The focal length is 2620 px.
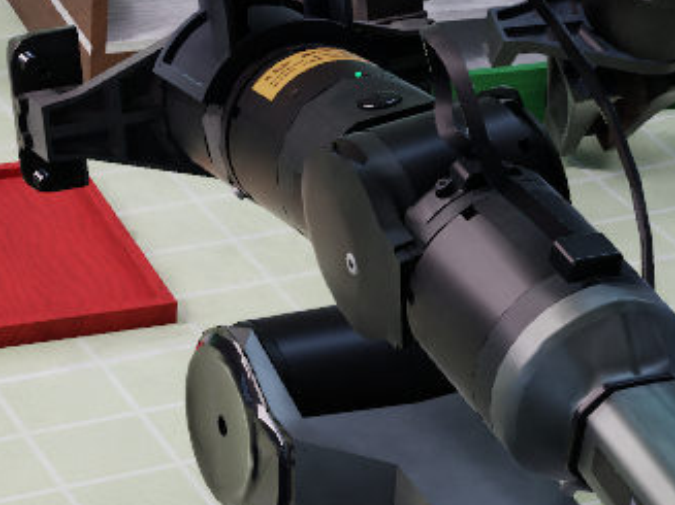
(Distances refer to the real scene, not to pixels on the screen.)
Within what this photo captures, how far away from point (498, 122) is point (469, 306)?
72mm

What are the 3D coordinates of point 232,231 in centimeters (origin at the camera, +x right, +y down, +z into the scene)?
(-4.6, -0.9, 115.5)

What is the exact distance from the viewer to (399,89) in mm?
783

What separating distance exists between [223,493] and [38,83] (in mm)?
158

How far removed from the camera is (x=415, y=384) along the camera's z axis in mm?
799

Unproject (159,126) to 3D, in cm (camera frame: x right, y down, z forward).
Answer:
(-5.9, -4.2, 87.2)

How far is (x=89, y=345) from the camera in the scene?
1060 millimetres

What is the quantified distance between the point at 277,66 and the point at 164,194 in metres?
0.374

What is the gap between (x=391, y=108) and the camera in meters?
0.769

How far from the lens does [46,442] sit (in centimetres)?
99.4

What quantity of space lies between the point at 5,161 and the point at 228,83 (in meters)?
0.397

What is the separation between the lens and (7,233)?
1.127 metres

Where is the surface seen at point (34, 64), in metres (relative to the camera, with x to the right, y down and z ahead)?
(-0.099, -0.061, 0.854)

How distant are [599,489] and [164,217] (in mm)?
526

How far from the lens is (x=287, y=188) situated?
78.3 centimetres

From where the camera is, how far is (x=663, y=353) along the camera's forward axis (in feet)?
2.216

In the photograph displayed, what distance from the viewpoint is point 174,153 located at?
876 mm
